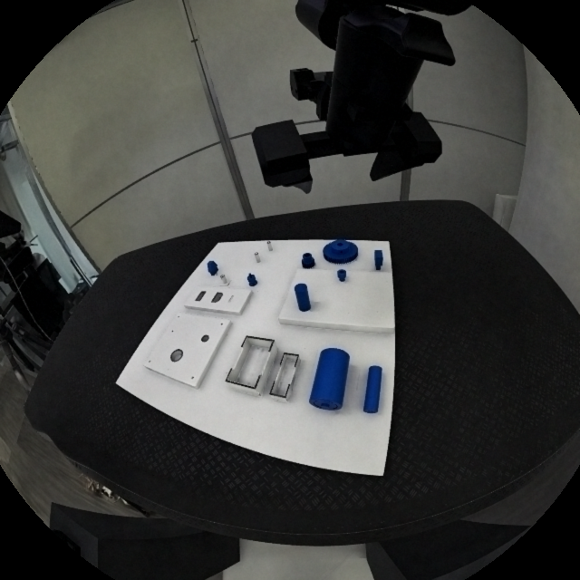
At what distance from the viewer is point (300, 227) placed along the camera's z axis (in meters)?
0.53

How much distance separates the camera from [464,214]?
46.2 centimetres

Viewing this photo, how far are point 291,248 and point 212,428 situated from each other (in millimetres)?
343

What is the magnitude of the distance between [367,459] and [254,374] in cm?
15.9

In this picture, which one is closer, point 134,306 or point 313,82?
point 313,82

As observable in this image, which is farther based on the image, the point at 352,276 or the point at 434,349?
the point at 352,276

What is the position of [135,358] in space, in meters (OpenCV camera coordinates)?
(-0.251, 0.111, 0.311)

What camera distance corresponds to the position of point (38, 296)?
3.116ft

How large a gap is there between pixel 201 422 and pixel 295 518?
0.485 feet

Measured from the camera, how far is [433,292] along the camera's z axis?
1.010 ft

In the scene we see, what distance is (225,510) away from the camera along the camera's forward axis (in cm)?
15.9

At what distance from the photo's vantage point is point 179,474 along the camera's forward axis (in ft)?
0.59

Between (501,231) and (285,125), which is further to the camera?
(501,231)

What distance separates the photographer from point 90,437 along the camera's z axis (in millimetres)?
210

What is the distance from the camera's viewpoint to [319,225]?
0.52 metres

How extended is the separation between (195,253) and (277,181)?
419mm

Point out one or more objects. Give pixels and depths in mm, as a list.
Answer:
- large blue gear (347, 255): 387 mm
- blue peg (301, 288): 287 mm
- blue thin rod (372, 403): 197 mm
- blue thick cylinder (333, 373): 213 mm

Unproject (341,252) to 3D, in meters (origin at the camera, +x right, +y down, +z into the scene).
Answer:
(0.087, -0.064, 0.388)
